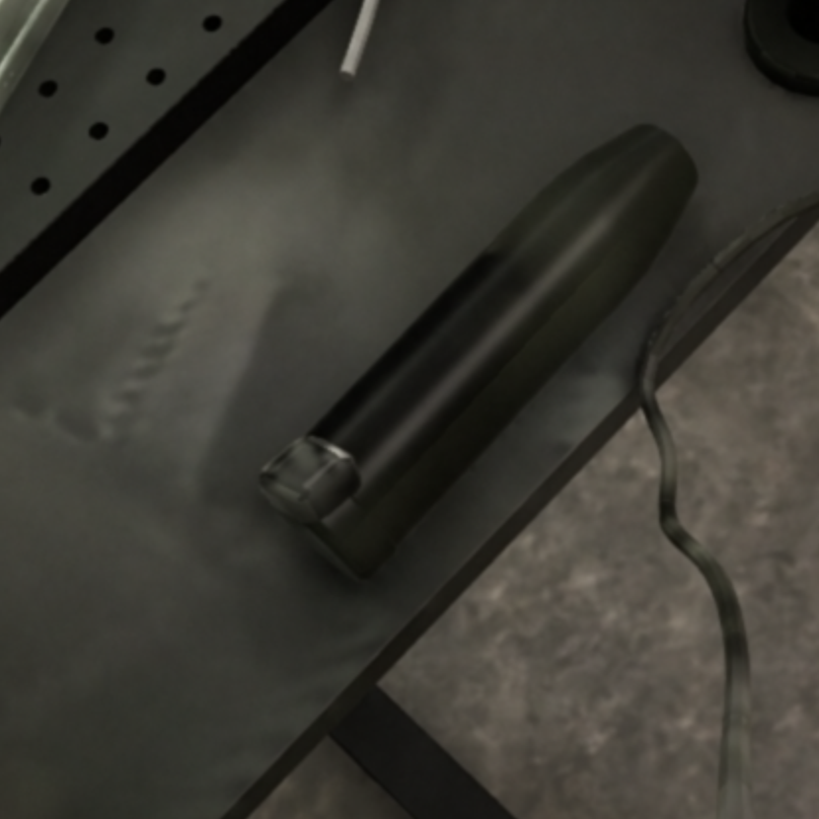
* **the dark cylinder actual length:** 0.151 m
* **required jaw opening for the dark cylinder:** 0.038 m
